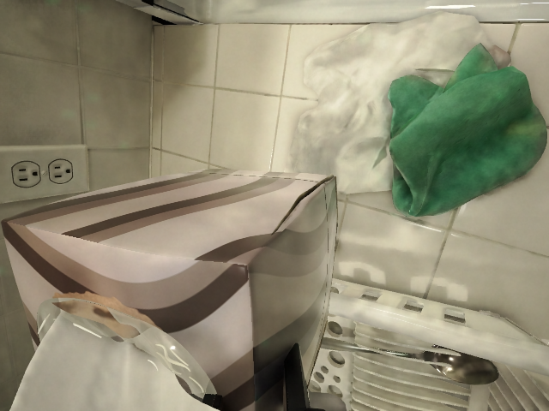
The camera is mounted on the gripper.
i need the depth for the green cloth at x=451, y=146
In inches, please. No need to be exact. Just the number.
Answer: 11
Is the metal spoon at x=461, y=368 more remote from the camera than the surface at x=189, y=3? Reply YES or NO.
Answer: NO
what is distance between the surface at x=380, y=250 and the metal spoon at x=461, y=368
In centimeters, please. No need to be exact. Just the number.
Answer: 14
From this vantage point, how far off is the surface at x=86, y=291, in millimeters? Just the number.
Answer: 104
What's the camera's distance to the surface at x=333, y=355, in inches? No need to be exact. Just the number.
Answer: 16
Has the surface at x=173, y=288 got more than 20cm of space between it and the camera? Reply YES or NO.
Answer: NO
